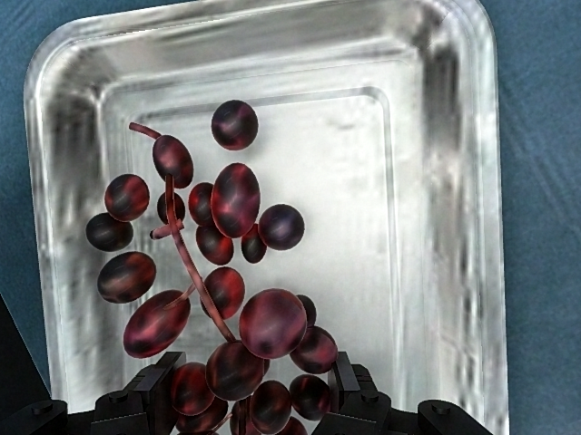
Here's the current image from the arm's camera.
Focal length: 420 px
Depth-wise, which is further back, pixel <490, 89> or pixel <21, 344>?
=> Pixel <21, 344>
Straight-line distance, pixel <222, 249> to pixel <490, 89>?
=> About 4.3in
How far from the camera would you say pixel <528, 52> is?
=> About 6.3in
